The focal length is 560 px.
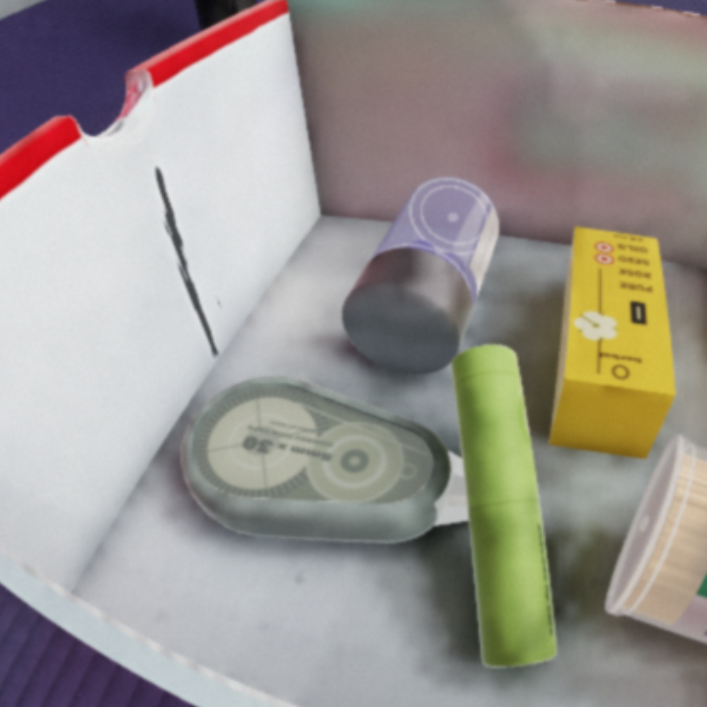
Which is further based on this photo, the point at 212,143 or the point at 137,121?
the point at 212,143

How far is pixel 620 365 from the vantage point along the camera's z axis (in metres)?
0.137

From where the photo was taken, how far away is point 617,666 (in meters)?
0.110

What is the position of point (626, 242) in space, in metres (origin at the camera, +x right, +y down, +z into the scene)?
(0.092, -0.037, 0.173)

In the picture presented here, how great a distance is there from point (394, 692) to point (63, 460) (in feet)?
0.332

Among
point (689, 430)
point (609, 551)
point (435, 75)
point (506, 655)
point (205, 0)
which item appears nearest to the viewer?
point (506, 655)

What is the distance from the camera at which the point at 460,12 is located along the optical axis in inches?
6.87

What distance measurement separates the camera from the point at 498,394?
0.422ft

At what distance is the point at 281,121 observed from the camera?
0.209 meters

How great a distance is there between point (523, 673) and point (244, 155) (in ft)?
0.598

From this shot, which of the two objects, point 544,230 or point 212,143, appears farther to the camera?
point 544,230

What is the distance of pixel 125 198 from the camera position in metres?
0.141

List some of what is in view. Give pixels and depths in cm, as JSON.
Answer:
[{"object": "yellow carton", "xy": [627, 402], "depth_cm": 13.5}, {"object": "correction tape", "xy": [247, 438], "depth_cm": 15.3}, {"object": "green lip balm stick", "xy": [501, 503], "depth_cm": 11.8}]

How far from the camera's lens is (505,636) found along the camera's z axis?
106 mm

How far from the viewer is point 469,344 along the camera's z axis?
190 millimetres

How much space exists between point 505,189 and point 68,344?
0.563 ft

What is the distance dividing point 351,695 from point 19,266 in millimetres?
125

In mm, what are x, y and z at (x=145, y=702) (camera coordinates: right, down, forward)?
(-54, 90, 120)
